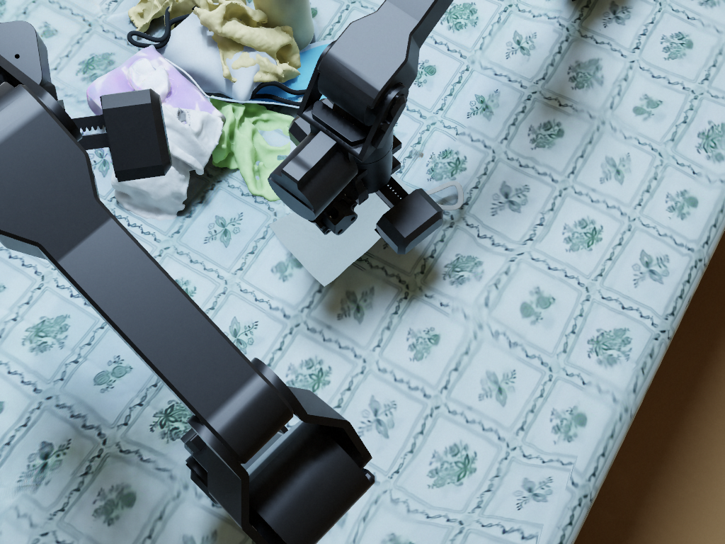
the spot at pixel <273, 97> observed depth: 40.9 inches
distance camera to the face mask at pixel <203, 58>: 39.9 inches
nearest to cam (the spot at pixel <723, 474>|the spot at pixel <233, 18>): the spot at pixel <233, 18>
the spot at pixel <106, 464> distance from lens: 34.4 inches
spatial distance the yellow towel at pixel <236, 36> to the face mask at pixel <203, 58>: 2.1 inches
the yellow towel at pixel <236, 36> camera range: 38.8 inches
range to the spot at pixel <248, 29>: 39.0 inches
